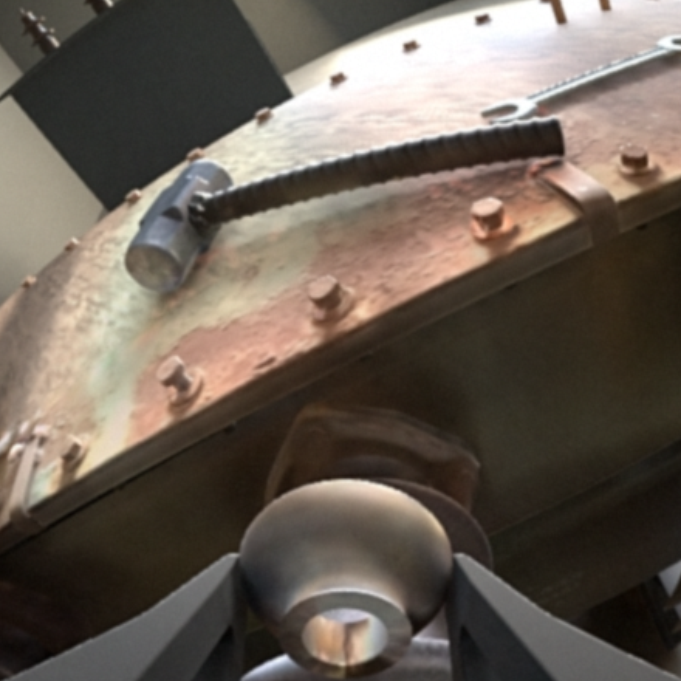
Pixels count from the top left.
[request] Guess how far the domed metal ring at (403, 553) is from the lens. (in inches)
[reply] The depth is 3.3 inches.
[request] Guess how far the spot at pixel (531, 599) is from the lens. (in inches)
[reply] The depth is 27.8 inches.
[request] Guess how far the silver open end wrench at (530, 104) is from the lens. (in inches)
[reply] The depth is 12.6 inches.
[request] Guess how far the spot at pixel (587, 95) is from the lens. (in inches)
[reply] The depth is 12.6 inches.
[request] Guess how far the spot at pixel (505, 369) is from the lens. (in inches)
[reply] The depth is 12.6 inches.
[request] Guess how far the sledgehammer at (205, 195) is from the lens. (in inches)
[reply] The depth is 14.5 inches.
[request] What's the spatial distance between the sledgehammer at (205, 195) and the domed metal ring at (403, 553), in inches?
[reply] 13.3 inches
